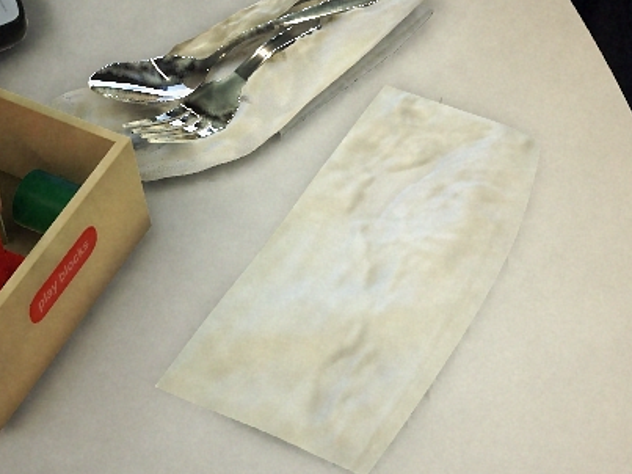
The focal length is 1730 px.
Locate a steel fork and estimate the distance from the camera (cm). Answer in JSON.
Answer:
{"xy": [214, 94], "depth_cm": 86.0}

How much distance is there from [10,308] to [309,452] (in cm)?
14.1

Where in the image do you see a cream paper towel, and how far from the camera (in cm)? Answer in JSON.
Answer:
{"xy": [408, 269], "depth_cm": 78.9}

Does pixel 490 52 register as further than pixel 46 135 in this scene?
Yes

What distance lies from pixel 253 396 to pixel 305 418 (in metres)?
0.026

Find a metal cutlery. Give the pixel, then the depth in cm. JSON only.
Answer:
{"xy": [152, 83], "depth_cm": 86.9}

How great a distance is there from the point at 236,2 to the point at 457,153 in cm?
15.8

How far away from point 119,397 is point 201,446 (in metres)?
0.046

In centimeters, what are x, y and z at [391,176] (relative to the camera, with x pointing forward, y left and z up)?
(82.9, -3.6, 2.9)

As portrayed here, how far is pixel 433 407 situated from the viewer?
29.51 inches

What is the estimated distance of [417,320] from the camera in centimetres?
77.3

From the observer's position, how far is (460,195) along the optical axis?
81.2 cm

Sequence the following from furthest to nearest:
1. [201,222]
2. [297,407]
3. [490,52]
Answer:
[490,52] → [201,222] → [297,407]

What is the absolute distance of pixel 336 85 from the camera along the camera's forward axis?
0.866m

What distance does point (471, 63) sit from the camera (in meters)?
0.871

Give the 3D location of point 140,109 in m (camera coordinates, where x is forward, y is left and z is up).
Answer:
(0.863, 0.088, 0.064)

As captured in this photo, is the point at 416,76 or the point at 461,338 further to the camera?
the point at 416,76

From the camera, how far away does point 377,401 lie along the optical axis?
29.55 inches

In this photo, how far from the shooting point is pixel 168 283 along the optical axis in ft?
2.625

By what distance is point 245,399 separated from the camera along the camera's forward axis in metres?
0.755
